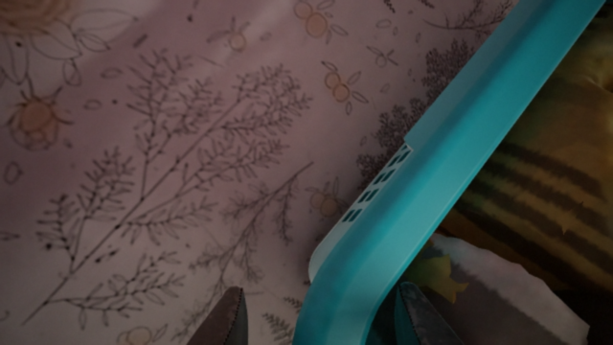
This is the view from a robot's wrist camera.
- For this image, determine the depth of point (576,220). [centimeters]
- About 9.8 cm.
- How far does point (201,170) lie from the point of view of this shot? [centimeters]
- About 17.0 cm.
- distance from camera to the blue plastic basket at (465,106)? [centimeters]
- About 9.5 cm.
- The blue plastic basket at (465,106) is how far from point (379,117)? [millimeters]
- About 110 mm.
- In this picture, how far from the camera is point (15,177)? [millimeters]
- About 145 mm.
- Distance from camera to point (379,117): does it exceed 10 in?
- No.
